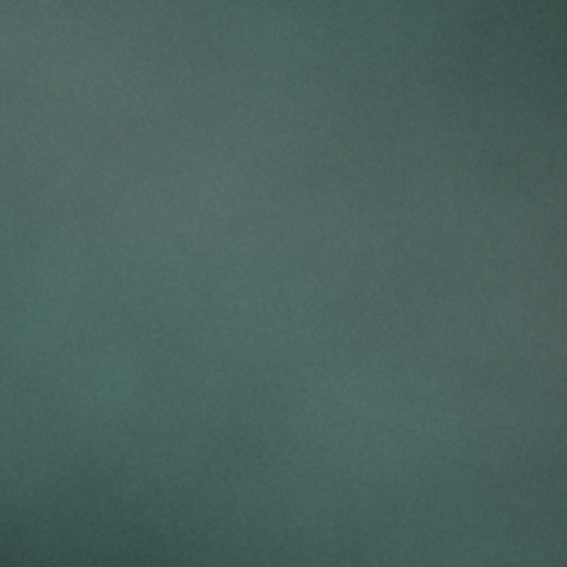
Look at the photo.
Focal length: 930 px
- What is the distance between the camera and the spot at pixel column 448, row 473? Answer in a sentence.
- The spot at pixel column 448, row 473 has a depth from the camera of 904 mm.
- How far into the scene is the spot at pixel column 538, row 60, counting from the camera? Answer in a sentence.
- The spot at pixel column 538, row 60 appears at a camera distance of 905 mm.
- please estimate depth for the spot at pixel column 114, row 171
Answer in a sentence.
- The depth of the spot at pixel column 114, row 171 is 892 mm.
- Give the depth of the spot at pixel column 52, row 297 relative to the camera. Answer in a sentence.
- The estimated depth of the spot at pixel column 52, row 297 from the camera is 890 mm.
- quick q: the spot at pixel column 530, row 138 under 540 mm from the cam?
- no
